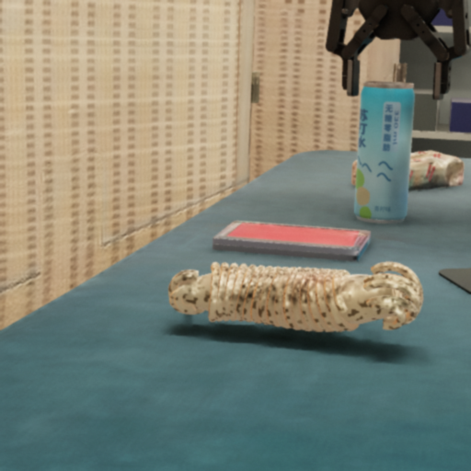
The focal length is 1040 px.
Q: 20 mm of clearance, enough for the blue drink can?
a) Yes b) No
A: b
Q: For this image, determine the depth of the blue drink can.
a) 342 mm b) 192 mm c) 1088 mm d) 610 mm
A: c
Q: What is the real-world size of the blue drink can at its longest?
a) 241 mm b) 148 mm c) 91 mm
A: b
Q: How far is the red flat case at (330, 238) from the blue drink can at (384, 190)?
a) 158 mm b) 746 mm c) 343 mm d) 73 mm
A: a
